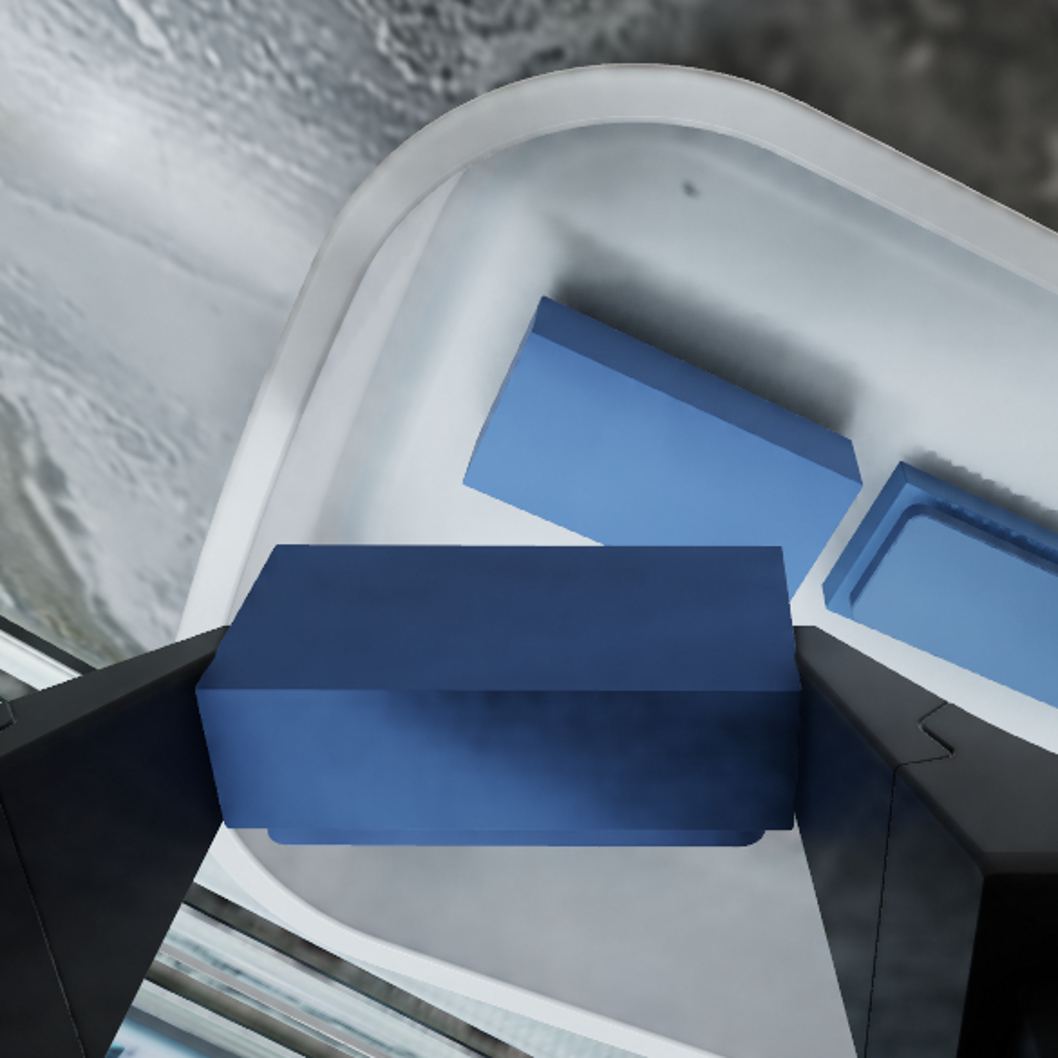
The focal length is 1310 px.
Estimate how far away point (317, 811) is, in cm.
14.6
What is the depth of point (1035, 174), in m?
0.231
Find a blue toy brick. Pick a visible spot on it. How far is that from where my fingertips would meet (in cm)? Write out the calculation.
Where the fingertips would meet: pixel (540, 650), depth ~ 16.0 cm
Blue toy brick: pixel (346, 653), depth ~ 14.3 cm
Forward = object depth - fingertip depth = 14.3 - 16.0 = -1.7 cm
Right of the fingertips ~ -2.0 cm
Down from the fingertips ~ -0.1 cm
Distance = sqrt(forward**2 + right**2 + down**2) = sqrt((-1.7)**2 + (-2.0)**2 + (-0.1)**2) = 2.6 cm
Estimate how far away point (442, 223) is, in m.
0.227
